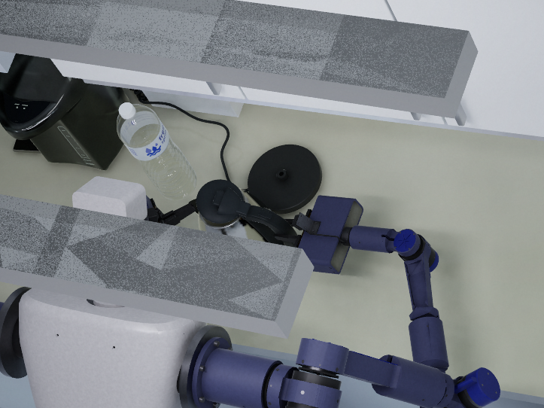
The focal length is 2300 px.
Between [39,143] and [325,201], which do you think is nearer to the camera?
[325,201]

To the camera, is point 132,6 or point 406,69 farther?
point 132,6

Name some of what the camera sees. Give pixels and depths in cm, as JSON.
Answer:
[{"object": "clear water bottle", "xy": [151, 150], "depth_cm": 464.9}]

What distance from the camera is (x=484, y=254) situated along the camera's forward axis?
14.879 feet

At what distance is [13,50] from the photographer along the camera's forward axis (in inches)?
111.67

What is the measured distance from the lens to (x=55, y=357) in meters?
4.042

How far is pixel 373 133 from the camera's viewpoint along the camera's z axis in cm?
475.8

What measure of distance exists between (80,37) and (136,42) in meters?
0.071

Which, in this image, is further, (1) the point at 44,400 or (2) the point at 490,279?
(2) the point at 490,279

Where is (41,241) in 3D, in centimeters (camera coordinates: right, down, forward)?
(-26.3, 4.3, 263.3)

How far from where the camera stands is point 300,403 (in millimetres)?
3879

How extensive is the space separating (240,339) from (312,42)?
6.465 ft

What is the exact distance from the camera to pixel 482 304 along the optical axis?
448.2 cm

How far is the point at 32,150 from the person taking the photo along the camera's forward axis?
5.006 m

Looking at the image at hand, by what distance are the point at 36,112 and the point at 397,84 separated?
221.3cm

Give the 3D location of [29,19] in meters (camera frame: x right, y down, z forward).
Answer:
(-0.295, -0.225, 2.801)

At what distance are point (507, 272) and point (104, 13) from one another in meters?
1.837

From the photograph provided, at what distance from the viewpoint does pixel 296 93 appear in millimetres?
2671
